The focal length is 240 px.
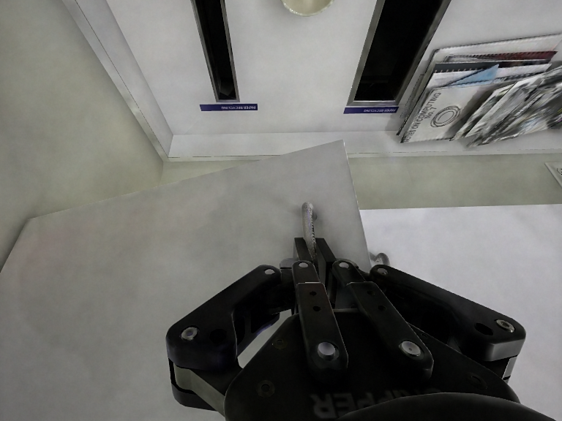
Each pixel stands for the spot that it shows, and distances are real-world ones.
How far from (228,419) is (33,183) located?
479 millimetres

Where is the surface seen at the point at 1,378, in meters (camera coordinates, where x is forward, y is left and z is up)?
(0.230, 0.265, -0.160)

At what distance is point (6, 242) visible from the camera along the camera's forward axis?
32.5 cm

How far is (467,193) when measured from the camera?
774mm

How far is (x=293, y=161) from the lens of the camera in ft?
0.776

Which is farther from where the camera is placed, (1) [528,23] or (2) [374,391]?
(1) [528,23]

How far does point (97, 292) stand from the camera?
240 mm

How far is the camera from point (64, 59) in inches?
16.83

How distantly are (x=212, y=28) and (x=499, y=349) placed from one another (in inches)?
50.55

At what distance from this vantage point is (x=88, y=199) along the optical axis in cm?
47.4

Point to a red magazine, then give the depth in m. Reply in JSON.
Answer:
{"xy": [533, 55], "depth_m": 0.634}

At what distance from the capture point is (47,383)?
0.694 feet

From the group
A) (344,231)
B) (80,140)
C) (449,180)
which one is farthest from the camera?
(449,180)

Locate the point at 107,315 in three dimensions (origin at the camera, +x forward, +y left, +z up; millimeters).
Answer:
(224, 160, -97)

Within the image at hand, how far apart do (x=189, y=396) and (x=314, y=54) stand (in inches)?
28.32

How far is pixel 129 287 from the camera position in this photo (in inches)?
9.07

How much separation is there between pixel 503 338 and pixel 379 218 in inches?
10.93

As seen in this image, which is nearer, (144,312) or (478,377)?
(478,377)
